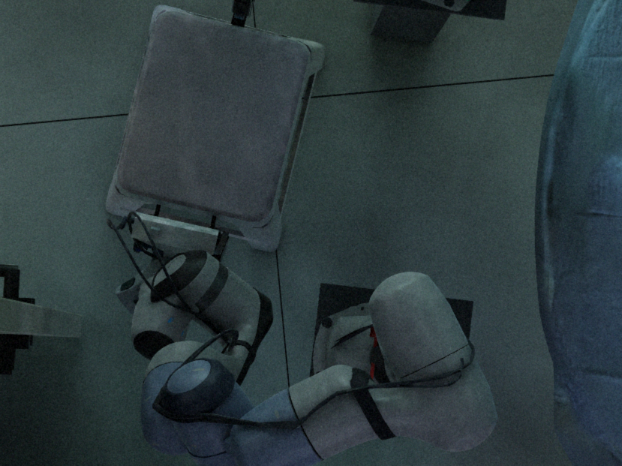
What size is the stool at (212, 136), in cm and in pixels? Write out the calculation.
True size ≈ 31.1 cm
Edges: (194, 213), (240, 26)
Size in pixels = √((240 − 194)² + (213 − 26)²) = 193 px
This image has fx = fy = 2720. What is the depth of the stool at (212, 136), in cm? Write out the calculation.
Distance = focal length × true size ÷ size in pixels = 2720 × 31.1 ÷ 193 = 438.3 cm
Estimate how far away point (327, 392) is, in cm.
367.8
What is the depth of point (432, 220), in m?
4.80
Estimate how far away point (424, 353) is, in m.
3.66
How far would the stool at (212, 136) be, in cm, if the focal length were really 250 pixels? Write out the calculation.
Distance = focal length × true size ÷ size in pixels = 250 × 31.1 ÷ 193 = 40.3 cm
